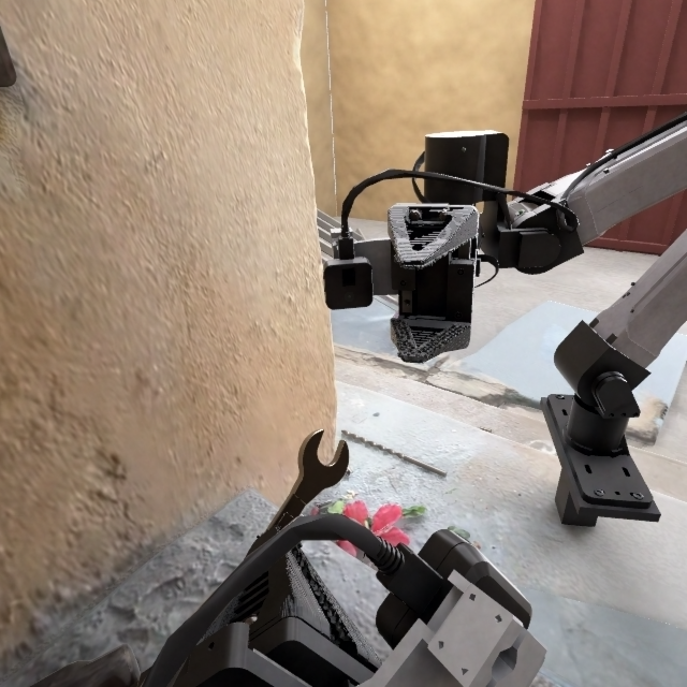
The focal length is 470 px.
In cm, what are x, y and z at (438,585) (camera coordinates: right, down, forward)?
(3.0, 7.6, 14.5)

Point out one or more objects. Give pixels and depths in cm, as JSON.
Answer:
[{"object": "dark brown open-ended wrench", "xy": [313, 479], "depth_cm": 25.7}]

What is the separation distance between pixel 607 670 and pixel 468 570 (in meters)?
0.449

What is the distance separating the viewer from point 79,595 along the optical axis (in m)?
0.388

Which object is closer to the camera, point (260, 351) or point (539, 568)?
point (260, 351)

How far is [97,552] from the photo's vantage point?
1.289 ft

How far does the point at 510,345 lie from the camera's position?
183.4 cm

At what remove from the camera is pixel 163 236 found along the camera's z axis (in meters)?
0.375

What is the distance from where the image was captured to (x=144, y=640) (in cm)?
39.2

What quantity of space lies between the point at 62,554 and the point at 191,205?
29.9 centimetres

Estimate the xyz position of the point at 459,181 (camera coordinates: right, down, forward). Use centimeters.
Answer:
(9.5, -13.2, 38.1)

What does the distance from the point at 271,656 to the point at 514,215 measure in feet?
1.365

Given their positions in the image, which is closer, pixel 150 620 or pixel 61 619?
pixel 61 619

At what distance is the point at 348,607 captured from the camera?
16.33 inches

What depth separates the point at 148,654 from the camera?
38.4 centimetres

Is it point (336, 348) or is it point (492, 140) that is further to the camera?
point (336, 348)

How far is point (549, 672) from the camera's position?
364 mm

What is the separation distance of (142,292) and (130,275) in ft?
0.055
